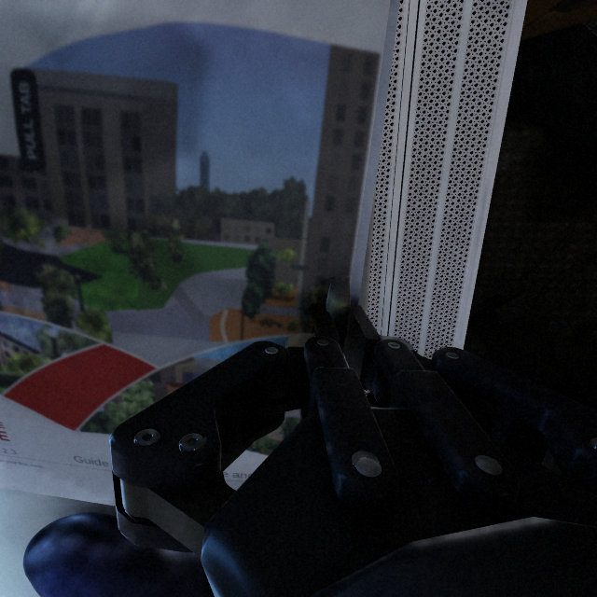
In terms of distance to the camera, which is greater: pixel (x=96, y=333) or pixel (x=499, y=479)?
Pixel (x=96, y=333).
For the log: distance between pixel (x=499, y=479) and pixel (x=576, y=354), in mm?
1183 mm.
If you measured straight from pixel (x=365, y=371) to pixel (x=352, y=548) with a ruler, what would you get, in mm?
81 mm.
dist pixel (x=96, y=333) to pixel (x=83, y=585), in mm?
173 mm.
